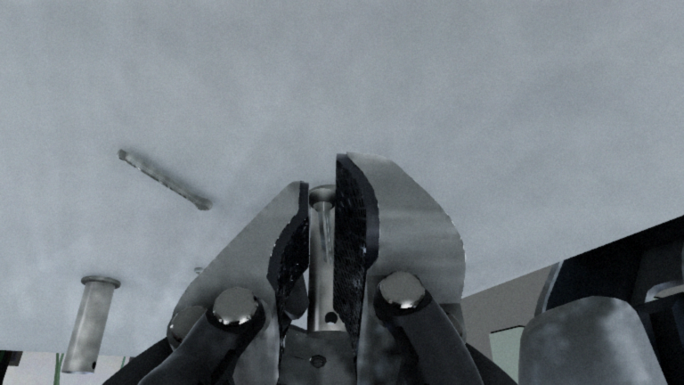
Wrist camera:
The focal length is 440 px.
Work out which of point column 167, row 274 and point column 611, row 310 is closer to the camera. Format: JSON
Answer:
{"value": "point column 167, row 274"}
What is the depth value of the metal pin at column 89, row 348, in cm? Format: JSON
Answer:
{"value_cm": 30.1}
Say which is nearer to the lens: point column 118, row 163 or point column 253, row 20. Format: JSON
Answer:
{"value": "point column 253, row 20"}
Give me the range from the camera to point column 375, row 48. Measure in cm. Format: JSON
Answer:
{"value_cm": 12.9}
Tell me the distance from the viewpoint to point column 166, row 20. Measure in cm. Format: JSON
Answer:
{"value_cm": 12.0}
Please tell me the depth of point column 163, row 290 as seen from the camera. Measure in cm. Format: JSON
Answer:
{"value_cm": 35.6}
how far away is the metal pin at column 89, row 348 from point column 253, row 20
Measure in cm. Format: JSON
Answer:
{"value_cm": 28.0}
